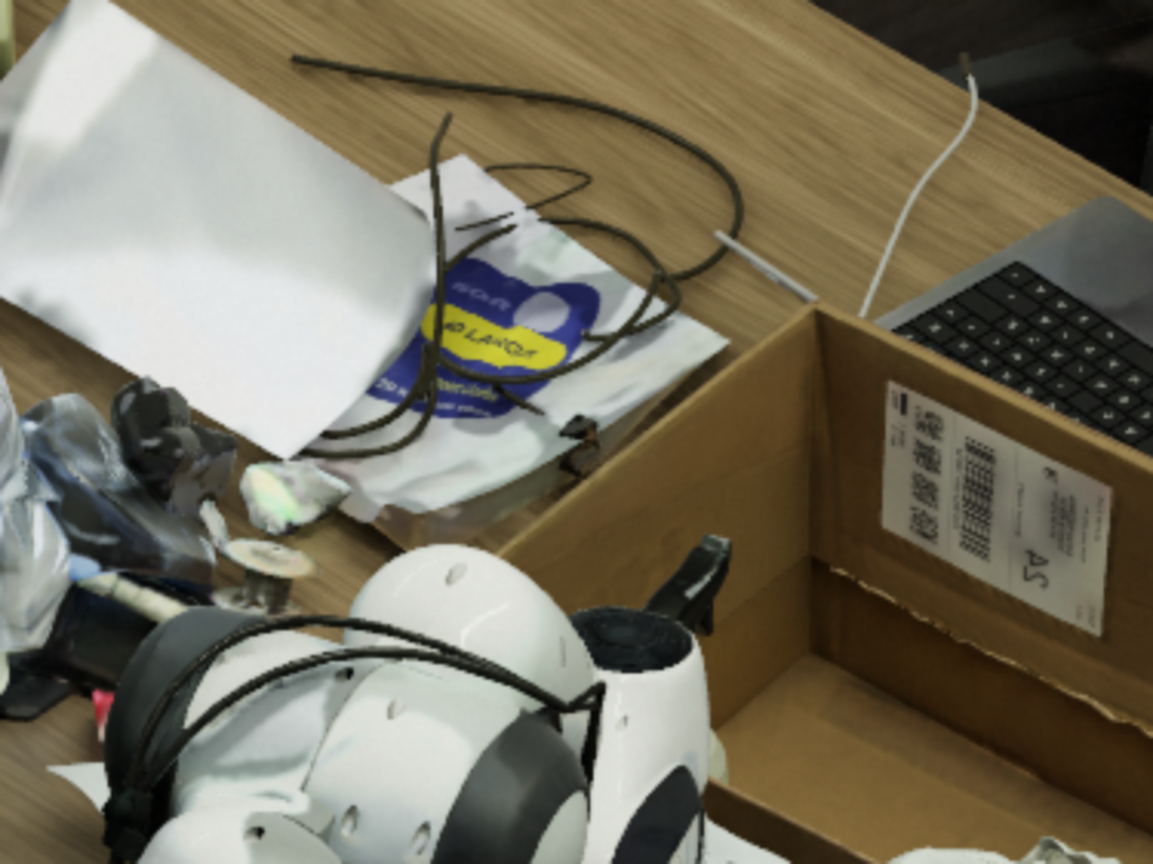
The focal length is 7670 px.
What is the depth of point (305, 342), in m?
4.501
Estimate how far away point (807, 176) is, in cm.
473.8
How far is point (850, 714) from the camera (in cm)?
432.8
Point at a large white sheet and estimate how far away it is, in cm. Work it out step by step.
Pixel: (127, 164)
Edge pixels: (99, 353), (263, 104)
Size in the image = sqrt((263 - 99)^2 + (353 - 104)^2) = 298 px
True size: about 17.6 cm
Depth = focal length * true size / size in the image = 7670 * 17.6 / 298 = 453.0 cm
